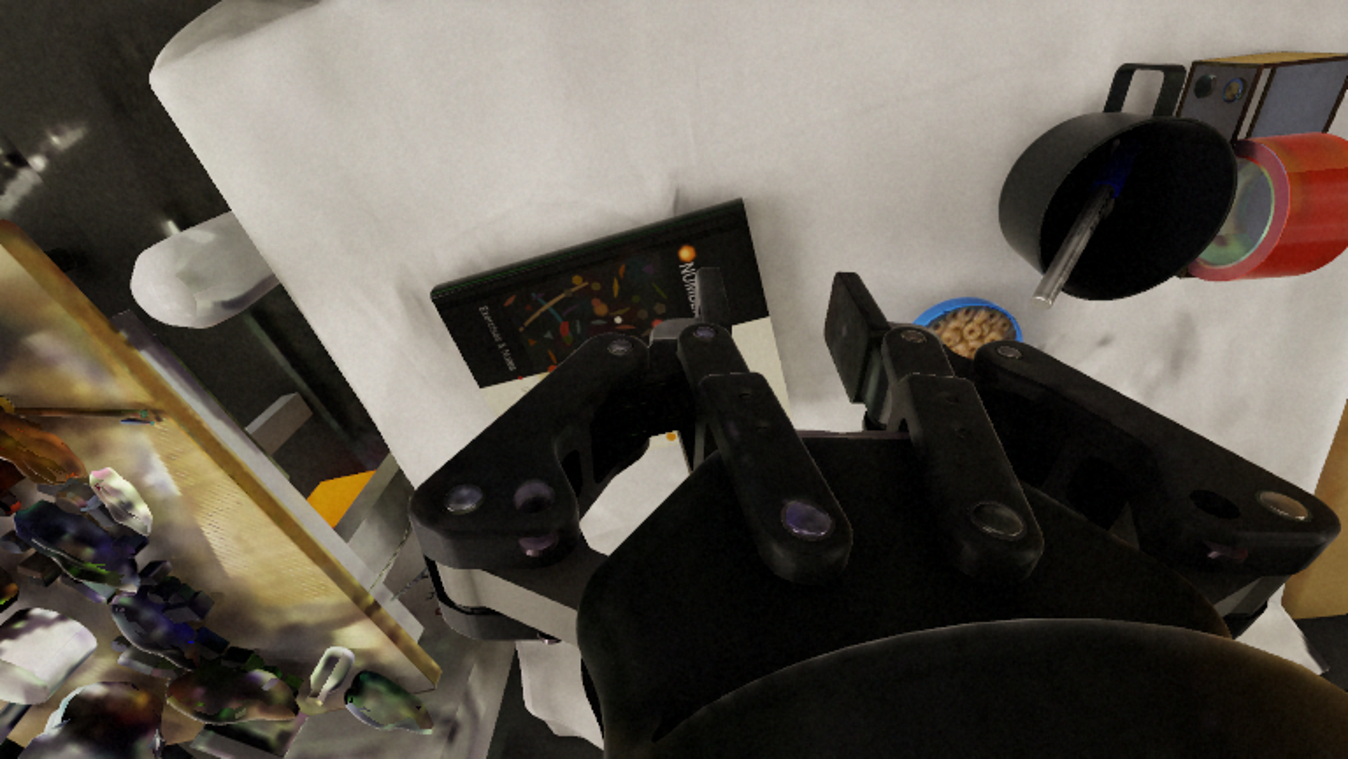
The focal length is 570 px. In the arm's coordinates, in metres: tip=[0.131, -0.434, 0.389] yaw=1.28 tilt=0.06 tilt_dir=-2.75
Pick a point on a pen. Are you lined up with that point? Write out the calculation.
Pen: pixel (1115, 171)
Spot straight below the gripper: (723, 133)
Offset right in the image ≈ 0.289 m
Offset up in the image ≈ -0.013 m
Image right, in the arm's axes = (cos(yaw), sin(yaw)) = (cos(1.28), sin(1.28)) = (0.287, 0.958)
Image up, in the arm's axes = (-sin(yaw), cos(yaw)) = (-0.958, 0.287)
Move = offset right × image right + offset up × image up = 0.289 × (0.287, 0.958) + (-0.013) × (-0.958, 0.287) = (0.095, 0.273) m
Goal = tip + move = (0.131, -0.434) + (0.095, 0.273) = (0.226, -0.161) m
Length of the move = √(0.095² + 0.273²) = 0.289 m
Lined up (within 0.02 m)? 0.289 ≥ 0.02, so no
